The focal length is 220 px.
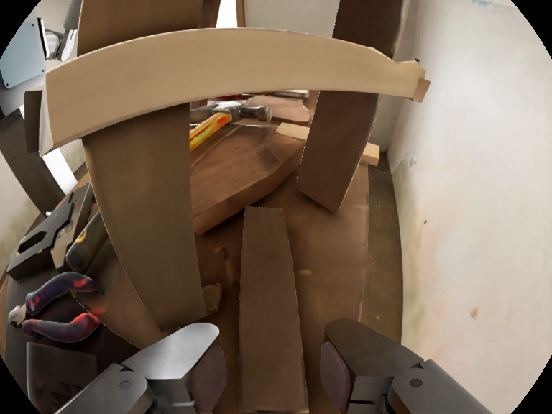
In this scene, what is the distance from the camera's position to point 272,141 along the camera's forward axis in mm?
252

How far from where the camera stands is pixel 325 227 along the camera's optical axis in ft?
0.643

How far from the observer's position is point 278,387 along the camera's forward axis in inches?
3.66

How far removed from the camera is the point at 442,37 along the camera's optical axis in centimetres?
68.7

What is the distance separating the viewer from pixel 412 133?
1.285 m

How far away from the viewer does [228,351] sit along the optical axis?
12.6 centimetres

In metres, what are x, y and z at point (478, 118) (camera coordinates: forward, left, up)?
(0.522, -0.784, 0.344)

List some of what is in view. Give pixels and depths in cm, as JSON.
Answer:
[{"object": "dark brown wood block", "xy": [277, 371], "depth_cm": 10.0}, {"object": "wooden stool", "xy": [146, 132], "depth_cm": 5.1}]

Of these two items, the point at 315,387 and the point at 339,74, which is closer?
the point at 339,74

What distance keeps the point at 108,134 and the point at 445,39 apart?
1.467 meters

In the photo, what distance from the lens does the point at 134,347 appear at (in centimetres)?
9.7

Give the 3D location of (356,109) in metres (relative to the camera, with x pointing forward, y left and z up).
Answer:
(0.142, -0.060, 0.072)

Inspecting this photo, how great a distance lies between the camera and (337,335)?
8.8cm

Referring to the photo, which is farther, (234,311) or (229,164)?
(229,164)

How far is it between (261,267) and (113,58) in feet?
0.466

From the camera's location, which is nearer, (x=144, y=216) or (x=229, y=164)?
(x=144, y=216)

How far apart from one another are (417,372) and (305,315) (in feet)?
0.330

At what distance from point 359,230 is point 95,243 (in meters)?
0.233
